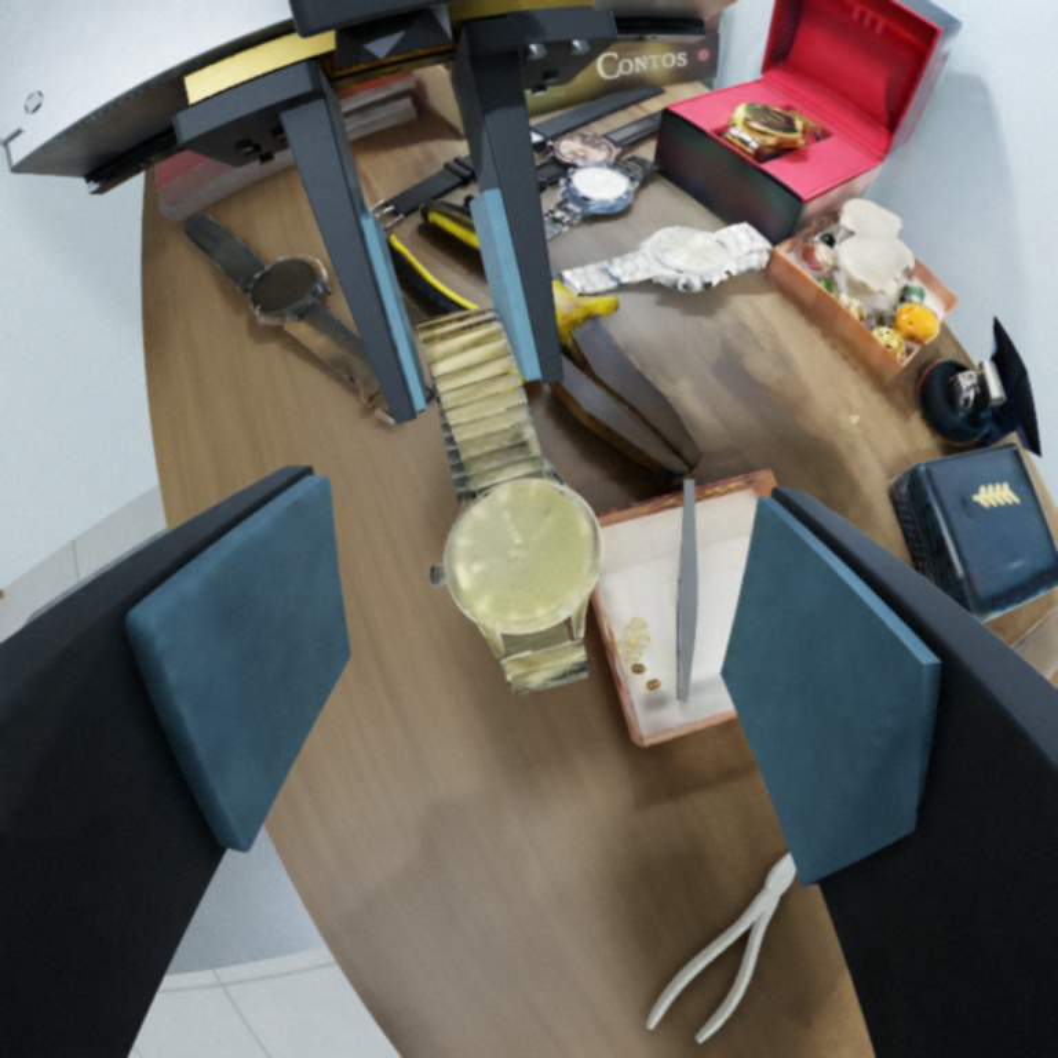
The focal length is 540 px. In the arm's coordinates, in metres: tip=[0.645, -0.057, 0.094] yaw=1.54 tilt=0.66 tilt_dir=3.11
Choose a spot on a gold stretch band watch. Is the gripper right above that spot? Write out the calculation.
Gold stretch band watch: pixel (546, 576)
Where the gripper would land: (536, 619)
Error right in the picture ~ 0.002 m
Error up in the picture ~ 0.009 m
Picture right, in the arm's axes = (cos(yaw), sin(yaw)) = (cos(1.54), sin(1.54)) = (0.031, 1.000)
Picture up, in the arm's axes = (-sin(yaw), cos(yaw)) = (-1.000, 0.031)
Move = error right * picture right + error up * picture up = 0.002 * (0.031, 1.000) + 0.009 * (-1.000, 0.031) = (-0.009, 0.002) m
New position = tip + move = (0.645, -0.057) + (-0.009, 0.002) = (0.636, -0.055) m
Distance to move = sqrt((-0.009)**2 + 0.002**2) = 0.009 m
Lined up (within 0.02 m)? 0.009 < 0.02, so yes
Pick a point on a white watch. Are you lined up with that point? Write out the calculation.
White watch: pixel (668, 261)
Where the gripper would land: (536, 619)
Error right in the picture ~ 0.058 m
Error up in the picture ~ 0.188 m
Picture right, in the arm's axes = (cos(yaw), sin(yaw)) = (cos(1.54), sin(1.54)) = (0.031, 1.000)
Picture up, in the arm's axes = (-sin(yaw), cos(yaw)) = (-1.000, 0.031)
Move = error right * picture right + error up * picture up = 0.058 * (0.031, 1.000) + 0.188 * (-1.000, 0.031) = (-0.186, 0.064) m
New position = tip + move = (0.645, -0.057) + (-0.186, 0.064) = (0.459, 0.007) m
Distance to move = sqrt((-0.186)**2 + 0.064**2) = 0.197 m
Lined up (within 0.02 m)? 0.197 >= 0.02, so no
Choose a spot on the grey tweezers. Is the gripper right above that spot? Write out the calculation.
Grey tweezers: pixel (682, 633)
Where the gripper would land: (536, 619)
Error right in the picture ~ 0.056 m
Error up in the picture ~ 0.008 m (measured in the arm's xy plane; from this camera angle, the point appears below the landing spot)
Picture right, in the arm's axes = (cos(yaw), sin(yaw)) = (cos(1.54), sin(1.54)) = (0.031, 1.000)
Picture up, in the arm's axes = (-sin(yaw), cos(yaw)) = (-1.000, 0.031)
Move = error right * picture right + error up * picture up = 0.056 * (0.031, 1.000) + 0.008 * (-1.000, 0.031) = (-0.006, 0.056) m
New position = tip + move = (0.645, -0.057) + (-0.006, 0.056) = (0.639, -0.001) m
Distance to move = sqrt((-0.006)**2 + 0.056**2) = 0.056 m
Lined up (within 0.02 m)? 0.056 >= 0.02, so no
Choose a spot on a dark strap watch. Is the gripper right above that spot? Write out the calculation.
Dark strap watch: pixel (284, 303)
Where the gripper would land: (536, 619)
Error right in the picture ~ -0.137 m
Error up in the picture ~ 0.161 m
Picture right, in the arm's axes = (cos(yaw), sin(yaw)) = (cos(1.54), sin(1.54)) = (0.031, 1.000)
Picture up, in the arm's axes = (-sin(yaw), cos(yaw)) = (-1.000, 0.031)
Move = error right * picture right + error up * picture up = -0.137 * (0.031, 1.000) + 0.161 * (-1.000, 0.031) = (-0.165, -0.132) m
New position = tip + move = (0.645, -0.057) + (-0.165, -0.132) = (0.480, -0.189) m
Distance to move = sqrt((-0.165)**2 + (-0.132)**2) = 0.211 m
Lined up (within 0.02 m)? 0.211 >= 0.02, so no
